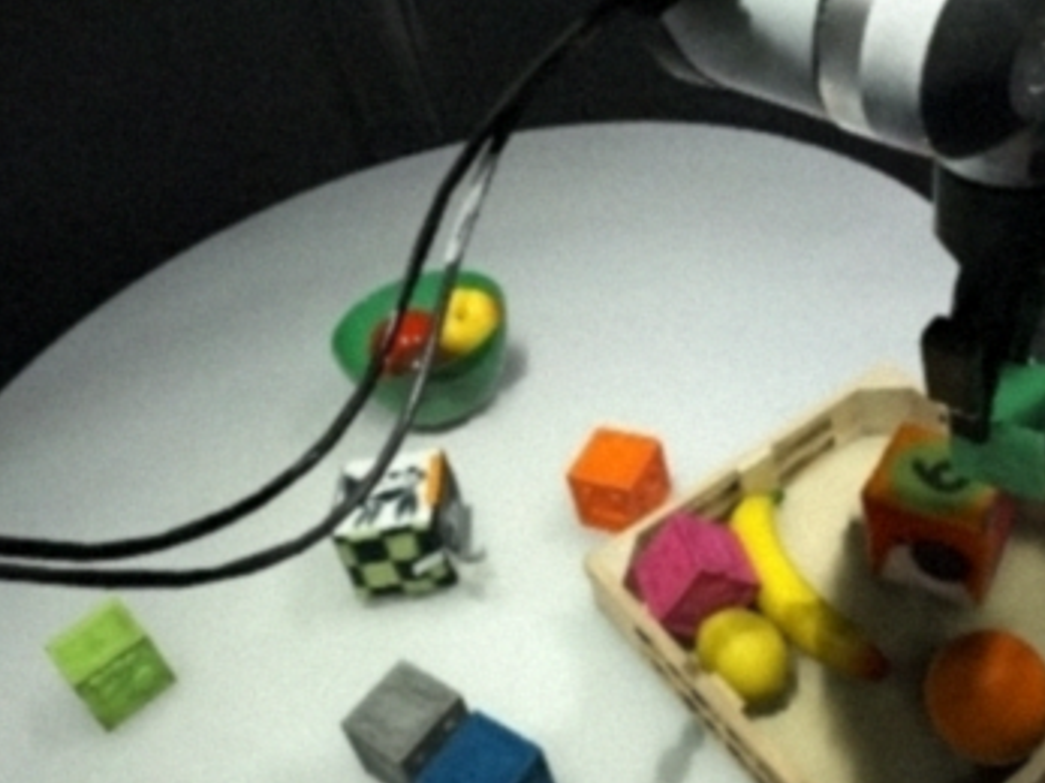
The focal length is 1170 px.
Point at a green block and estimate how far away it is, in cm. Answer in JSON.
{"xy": [1013, 459], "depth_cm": 64.8}
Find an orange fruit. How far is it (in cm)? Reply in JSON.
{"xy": [995, 712], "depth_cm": 63.4}
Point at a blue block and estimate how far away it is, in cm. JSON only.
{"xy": [510, 772], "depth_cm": 67.1}
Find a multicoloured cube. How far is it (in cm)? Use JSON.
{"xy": [941, 513], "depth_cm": 72.7}
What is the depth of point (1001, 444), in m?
0.647
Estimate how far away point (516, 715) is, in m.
0.761
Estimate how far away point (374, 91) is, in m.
1.535
